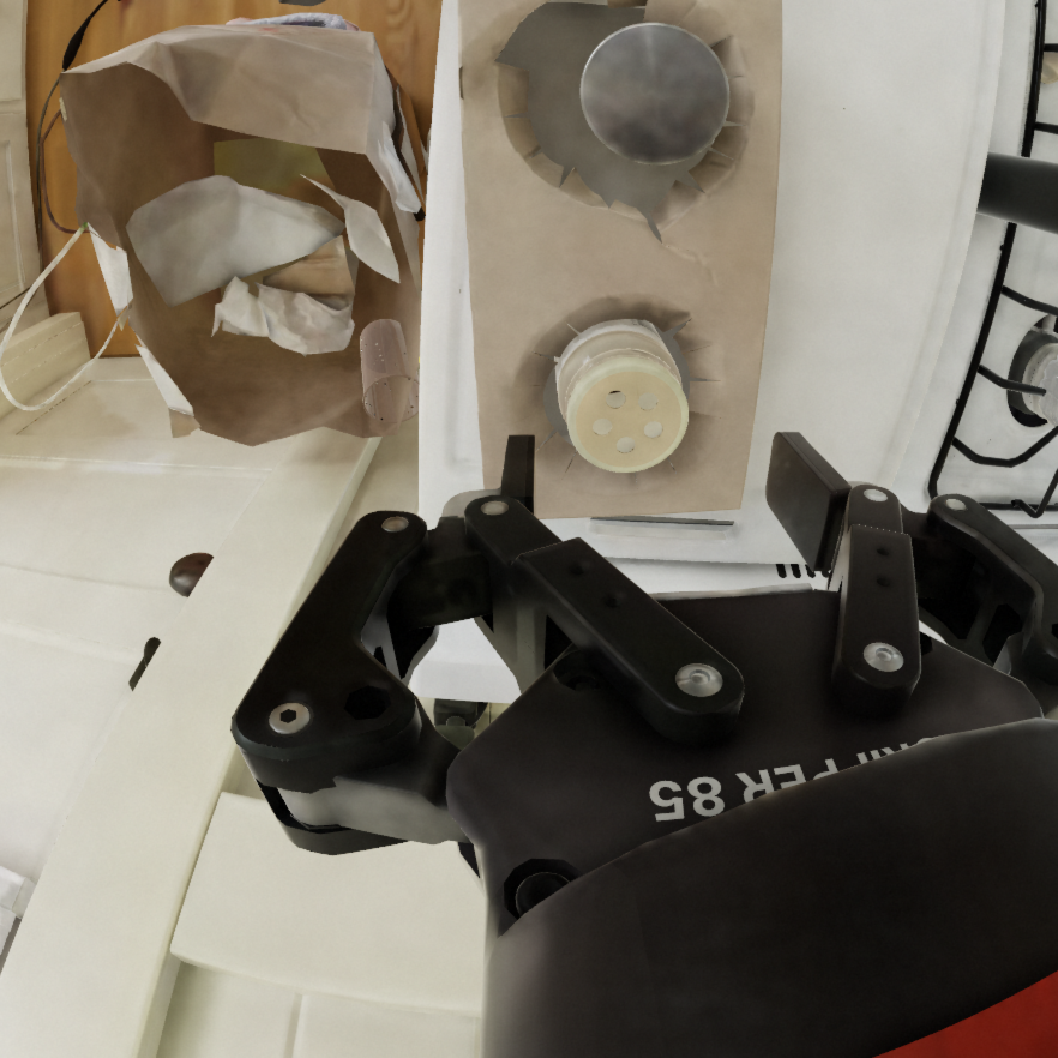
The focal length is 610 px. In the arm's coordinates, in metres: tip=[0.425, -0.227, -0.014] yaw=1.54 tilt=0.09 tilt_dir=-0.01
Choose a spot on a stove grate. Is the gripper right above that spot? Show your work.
Stove grate: pixel (1053, 130)
Where the gripper would land: (635, 409)
Error right in the image ≈ 0.291 m
Error up in the image ≈ 0.132 m
Image right, in the arm's axes = (cos(yaw), sin(yaw)) = (cos(1.54), sin(1.54)) = (0.031, 1.000)
Image up, in the arm's axes = (-sin(yaw), cos(yaw)) = (-1.000, 0.031)
Move = error right × image right + error up × image up = 0.291 × (0.031, 1.000) + 0.132 × (-1.000, 0.031) = (-0.123, 0.295) m
Target = tip + move = (0.425, -0.227) + (-0.123, 0.295) = (0.302, 0.068) m
Length of the move = √((-0.123)² + 0.295²) = 0.320 m
Lined up (within 0.02 m)? 0.320 ≥ 0.02, so no
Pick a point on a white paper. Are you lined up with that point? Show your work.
White paper: pixel (218, 239)
Where the gripper would land: (635, 409)
Error right in the image ≈ -0.288 m
Error up in the image ≈ 0.028 m
Image right, in the arm's axes = (cos(yaw), sin(yaw)) = (cos(1.54), sin(1.54)) = (0.031, 1.000)
Image up, in the arm's axes = (-sin(yaw), cos(yaw)) = (-1.000, 0.031)
Move = error right × image right + error up × image up = -0.288 × (0.031, 1.000) + 0.028 × (-1.000, 0.031) = (-0.037, -0.287) m
Target = tip + move = (0.425, -0.227) + (-0.037, -0.287) = (0.388, -0.514) m
Length of the move = √((-0.037)² + (-0.287)²) = 0.289 m
Lined up (within 0.02 m)? 0.289 ≥ 0.02, so no
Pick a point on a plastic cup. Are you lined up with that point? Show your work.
Plastic cup: pixel (391, 353)
Where the gripper would land: (635, 409)
Error right in the image ≈ -0.152 m
Error up in the image ≈ -0.083 m, after correcting for the viewing angle (in raw pixels, the point is above the landing spot)
Image right, in the arm's axes = (cos(yaw), sin(yaw)) = (cos(1.54), sin(1.54)) = (0.031, 1.000)
Image up, in the arm's axes = (-sin(yaw), cos(yaw)) = (-1.000, 0.031)
Move = error right × image right + error up × image up = -0.152 × (0.031, 1.000) + (-0.083) × (-1.000, 0.031) = (0.078, -0.155) m
Target = tip + move = (0.425, -0.227) + (0.078, -0.155) = (0.503, -0.382) m
Length of the move = √(0.078² + (-0.155)²) = 0.174 m
Lined up (within 0.02 m)? 0.174 ≥ 0.02, so no
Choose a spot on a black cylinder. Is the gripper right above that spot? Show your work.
Black cylinder: pixel (1043, 186)
Where the gripper would land: (635, 409)
Error right in the image ≈ 0.224 m
Error up in the image ≈ 0.091 m
Image right, in the arm's axes = (cos(yaw), sin(yaw)) = (cos(1.54), sin(1.54)) = (0.031, 1.000)
Image up, in the arm's axes = (-sin(yaw), cos(yaw)) = (-1.000, 0.031)
Move = error right × image right + error up × image up = 0.224 × (0.031, 1.000) + 0.091 × (-1.000, 0.031) = (-0.084, 0.227) m
Target = tip + move = (0.425, -0.227) + (-0.084, 0.227) = (0.341, 0.000) m
Length of the move = √((-0.084)² + 0.227²) = 0.242 m
Lined up (within 0.02 m)? 0.242 ≥ 0.02, so no
